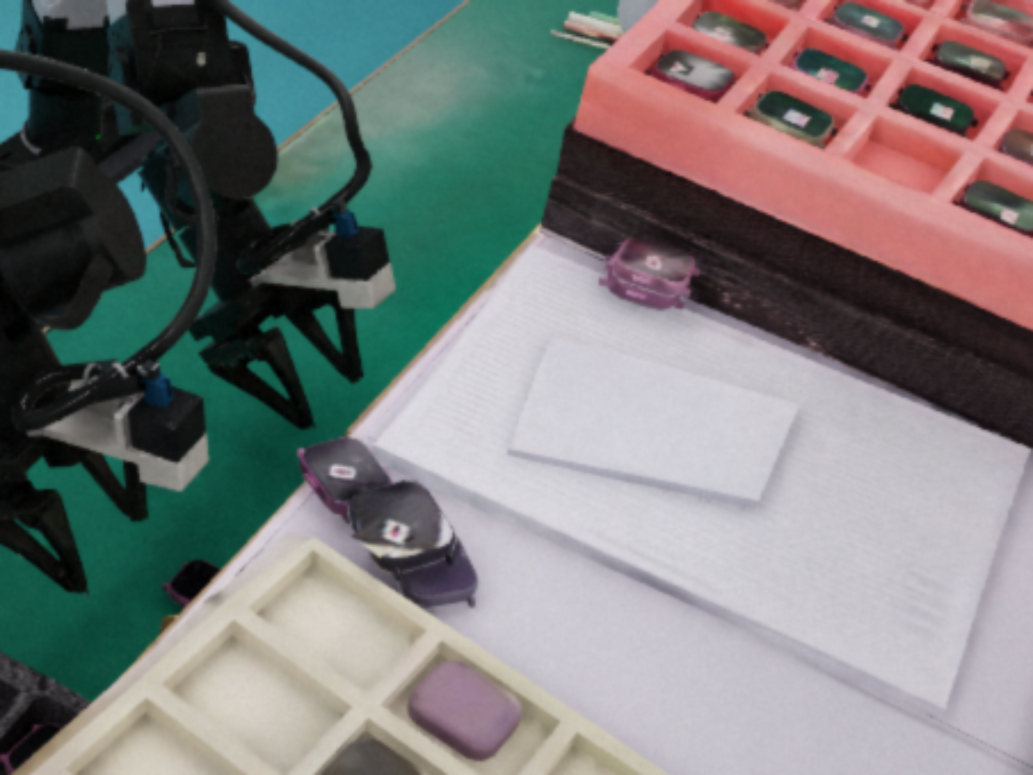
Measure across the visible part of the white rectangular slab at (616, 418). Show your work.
Physical span ≈ 13.5 cm
Edges: (528, 394), (774, 463)
Apparent span = sqrt((774 - 528)^2 + (463 - 394)^2) = 255 px
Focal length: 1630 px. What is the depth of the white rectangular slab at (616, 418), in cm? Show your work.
Depth = focal length * physical span / apparent span = 1630 * 13.5 / 255 = 86.3 cm
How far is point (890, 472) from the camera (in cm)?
87.9
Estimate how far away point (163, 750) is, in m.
0.68
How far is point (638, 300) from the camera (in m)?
0.95
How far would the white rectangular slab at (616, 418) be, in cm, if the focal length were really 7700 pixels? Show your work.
Depth = focal length * physical span / apparent span = 7700 * 13.5 / 255 = 407.6 cm
